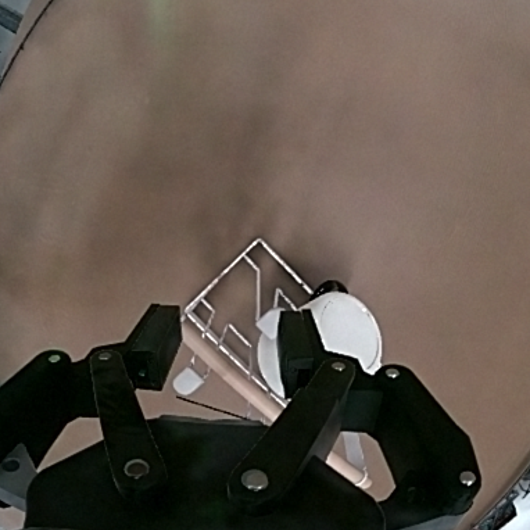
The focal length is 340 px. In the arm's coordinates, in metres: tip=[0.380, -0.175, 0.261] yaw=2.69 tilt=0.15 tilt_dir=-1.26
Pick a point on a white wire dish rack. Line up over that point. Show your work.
White wire dish rack: pixel (240, 383)
Going straight down, the gripper lands at: (265, 254)
Offset right in the picture ≈ -0.004 m
Offset up in the picture ≈ -0.073 m
Picture right, in the arm's axes = (cos(yaw), sin(yaw)) = (cos(2.69), sin(2.69)) = (-0.900, 0.436)
Picture up, in the arm's axes = (-sin(yaw), cos(yaw)) = (-0.436, -0.900)
Move = offset right · picture right + offset up · picture up = -0.004 · (-0.900, 0.436) + (-0.073) · (-0.436, -0.900) = (0.035, 0.064) m
New position = tip + move = (0.380, -0.175) + (0.035, 0.064) = (0.415, -0.111) m
Distance to move = √(0.035² + 0.064²) = 0.073 m
Already lined up (within 0.02 m)? 0.073 ≥ 0.02, so no
